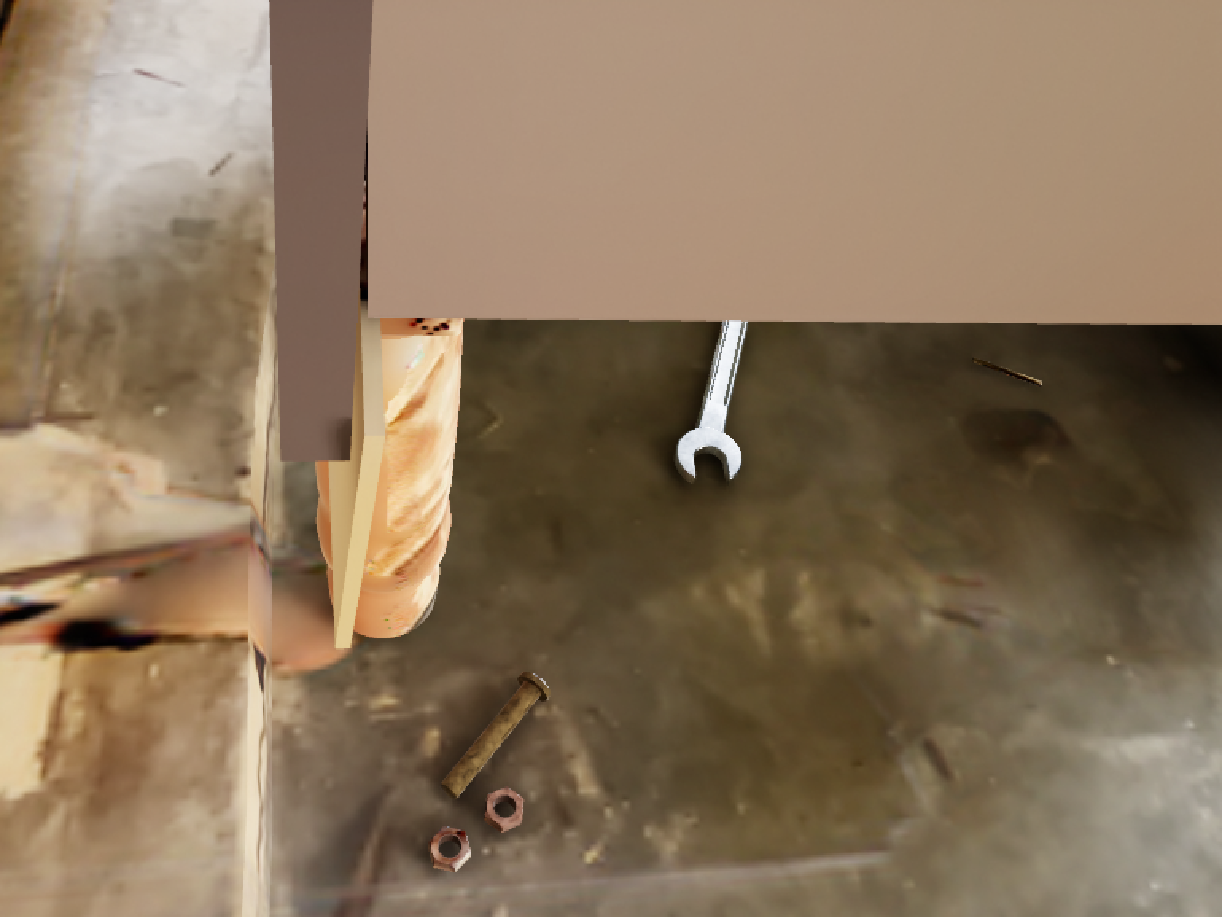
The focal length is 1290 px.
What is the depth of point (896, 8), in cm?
20.1
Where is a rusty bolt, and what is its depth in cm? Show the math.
Location: (467, 764)
Edges: (440, 788), (540, 679)
Apparent size = sqrt((540 - 440)^2 + (788 - 679)^2) = 148 px
Real size: about 6.5 cm
Depth = focal length * real size / apparent size = 1290 * 6.5 / 148 = 56.7 cm
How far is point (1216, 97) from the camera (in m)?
0.226
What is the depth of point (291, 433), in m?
0.258
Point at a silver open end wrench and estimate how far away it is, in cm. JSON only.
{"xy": [724, 368], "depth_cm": 72.3}
